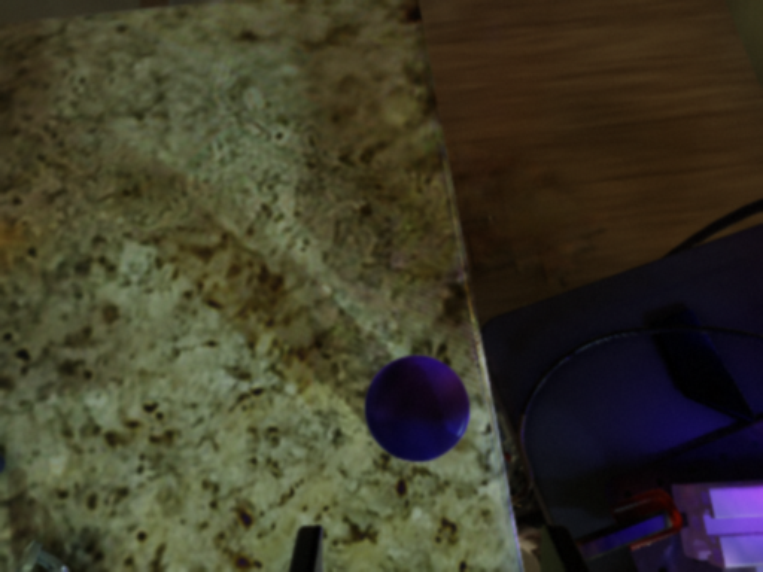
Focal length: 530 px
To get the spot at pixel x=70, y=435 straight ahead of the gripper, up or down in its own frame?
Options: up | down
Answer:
down
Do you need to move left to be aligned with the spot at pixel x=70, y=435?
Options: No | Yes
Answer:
Yes
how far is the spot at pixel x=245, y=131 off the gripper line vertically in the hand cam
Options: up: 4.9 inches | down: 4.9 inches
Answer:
up: 4.9 inches
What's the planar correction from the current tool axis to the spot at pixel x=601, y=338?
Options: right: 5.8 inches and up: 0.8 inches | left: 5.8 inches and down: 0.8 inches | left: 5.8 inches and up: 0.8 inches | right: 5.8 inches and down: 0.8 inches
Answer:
right: 5.8 inches and down: 0.8 inches
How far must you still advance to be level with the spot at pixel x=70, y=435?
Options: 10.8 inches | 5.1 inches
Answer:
5.1 inches
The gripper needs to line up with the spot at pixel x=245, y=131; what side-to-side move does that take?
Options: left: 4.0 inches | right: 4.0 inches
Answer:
left: 4.0 inches
